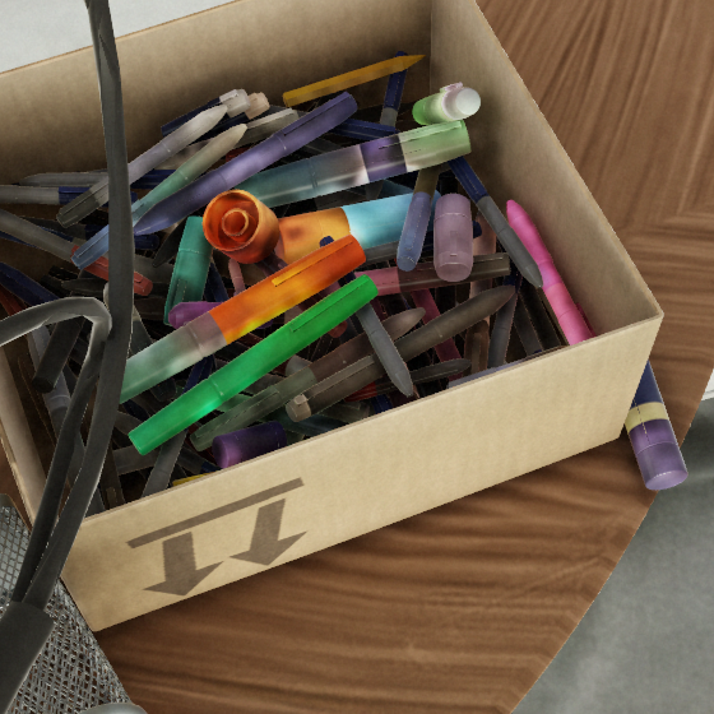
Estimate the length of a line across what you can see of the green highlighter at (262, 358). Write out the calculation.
True size ~ 11.1 cm
Endpoints: (134, 446), (373, 282)
Apparent size = sqrt((373 - 134)**2 + (446 - 282)**2) = 290 px
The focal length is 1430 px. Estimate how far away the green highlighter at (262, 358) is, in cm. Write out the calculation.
Depth = focal length * true size / apparent size = 1430 * 11.1 / 290 = 54.7 cm
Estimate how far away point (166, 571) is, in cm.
53.8
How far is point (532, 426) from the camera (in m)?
0.553
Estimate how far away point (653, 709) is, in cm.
101.6
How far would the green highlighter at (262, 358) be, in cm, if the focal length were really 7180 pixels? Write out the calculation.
Depth = focal length * true size / apparent size = 7180 * 11.1 / 290 = 274.8 cm
